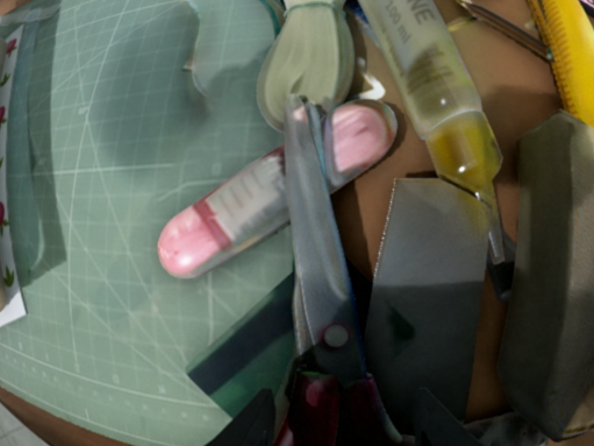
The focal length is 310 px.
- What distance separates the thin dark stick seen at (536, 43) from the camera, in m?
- 0.12 m
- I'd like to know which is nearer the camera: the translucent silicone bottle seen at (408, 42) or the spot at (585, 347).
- The spot at (585, 347)
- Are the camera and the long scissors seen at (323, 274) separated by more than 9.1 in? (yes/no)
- No
